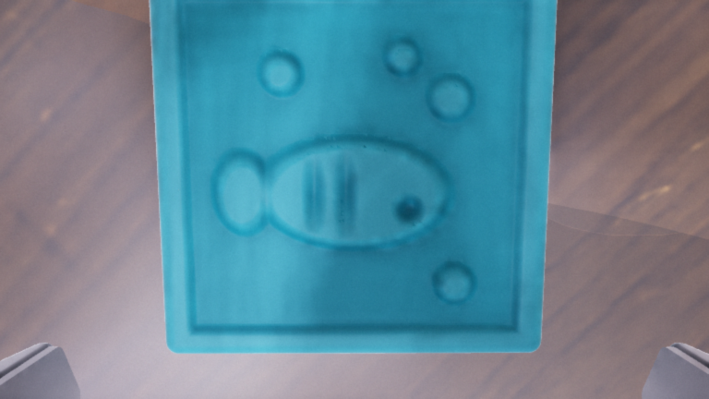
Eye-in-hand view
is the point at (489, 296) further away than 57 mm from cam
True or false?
True
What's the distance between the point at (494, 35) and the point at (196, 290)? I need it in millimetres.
54 mm
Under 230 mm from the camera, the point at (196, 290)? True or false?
True
